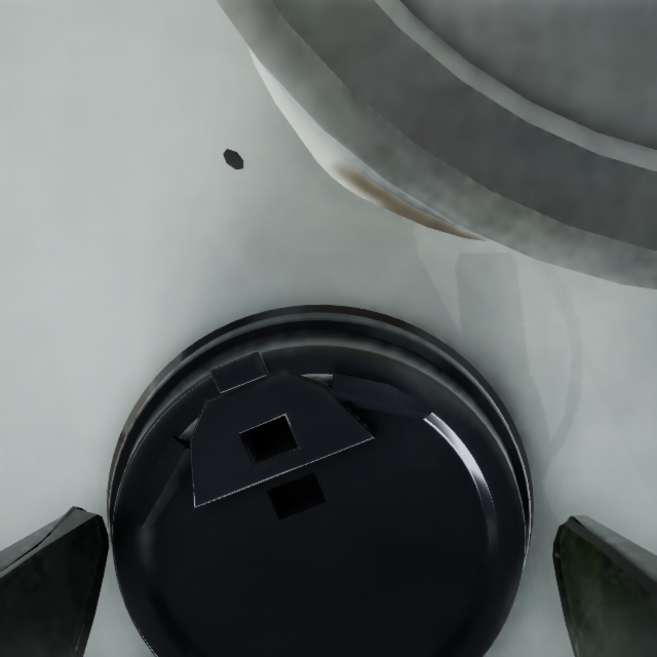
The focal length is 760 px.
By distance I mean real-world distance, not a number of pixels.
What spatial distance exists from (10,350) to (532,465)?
11.3 centimetres

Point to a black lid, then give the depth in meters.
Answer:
(347,496), 0.148 meters

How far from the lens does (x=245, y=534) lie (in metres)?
0.149

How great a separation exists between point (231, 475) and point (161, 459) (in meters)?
0.014

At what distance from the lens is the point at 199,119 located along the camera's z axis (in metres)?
0.150

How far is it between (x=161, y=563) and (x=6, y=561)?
0.042m

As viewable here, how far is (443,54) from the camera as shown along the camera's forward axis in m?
0.029

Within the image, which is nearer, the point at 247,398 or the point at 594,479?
the point at 247,398

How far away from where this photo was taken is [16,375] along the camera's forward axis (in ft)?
0.522

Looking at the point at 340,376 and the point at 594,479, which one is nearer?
the point at 340,376

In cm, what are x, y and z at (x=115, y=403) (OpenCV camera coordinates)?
(-4.5, 1.6, 16.0)

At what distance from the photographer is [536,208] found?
0.096 ft

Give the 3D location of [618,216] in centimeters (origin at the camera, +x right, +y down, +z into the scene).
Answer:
(1.1, -0.4, 2.9)

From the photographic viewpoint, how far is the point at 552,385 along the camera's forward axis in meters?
0.159

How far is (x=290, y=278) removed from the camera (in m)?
0.155

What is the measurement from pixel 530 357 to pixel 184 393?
0.233 feet

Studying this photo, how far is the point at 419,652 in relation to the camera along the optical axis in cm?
15.3
